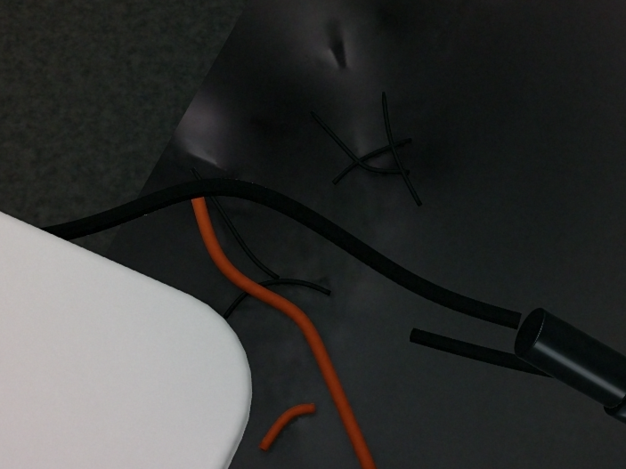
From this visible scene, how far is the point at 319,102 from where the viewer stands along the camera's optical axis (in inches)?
49.21

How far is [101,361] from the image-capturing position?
29.8cm

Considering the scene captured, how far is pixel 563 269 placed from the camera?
3.920 feet

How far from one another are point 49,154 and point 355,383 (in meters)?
0.421

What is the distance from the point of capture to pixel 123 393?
0.968ft

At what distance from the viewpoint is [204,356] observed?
0.301m

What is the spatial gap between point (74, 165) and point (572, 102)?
22.86 inches

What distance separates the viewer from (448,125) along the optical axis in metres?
1.252

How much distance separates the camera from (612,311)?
3.873ft

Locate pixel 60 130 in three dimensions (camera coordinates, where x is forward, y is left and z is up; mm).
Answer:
(1214, 282, 116)

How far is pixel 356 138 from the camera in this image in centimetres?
123.6

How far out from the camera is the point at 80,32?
1263 millimetres

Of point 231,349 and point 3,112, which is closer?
point 231,349

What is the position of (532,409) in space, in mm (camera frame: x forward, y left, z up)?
(1132, -229, -184)

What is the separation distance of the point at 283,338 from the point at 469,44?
0.432m

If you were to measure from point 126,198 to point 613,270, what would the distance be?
54.4 centimetres

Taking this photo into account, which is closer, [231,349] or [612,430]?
[231,349]

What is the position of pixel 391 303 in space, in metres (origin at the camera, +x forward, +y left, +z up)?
(1.165, -0.084, -0.074)

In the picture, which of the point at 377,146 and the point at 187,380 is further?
the point at 377,146

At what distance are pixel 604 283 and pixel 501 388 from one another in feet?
0.565

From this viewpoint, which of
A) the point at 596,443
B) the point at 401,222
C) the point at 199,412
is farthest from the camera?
the point at 401,222

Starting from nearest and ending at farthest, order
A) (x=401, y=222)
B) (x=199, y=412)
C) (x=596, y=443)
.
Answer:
1. (x=199, y=412)
2. (x=596, y=443)
3. (x=401, y=222)

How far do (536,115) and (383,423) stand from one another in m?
0.413
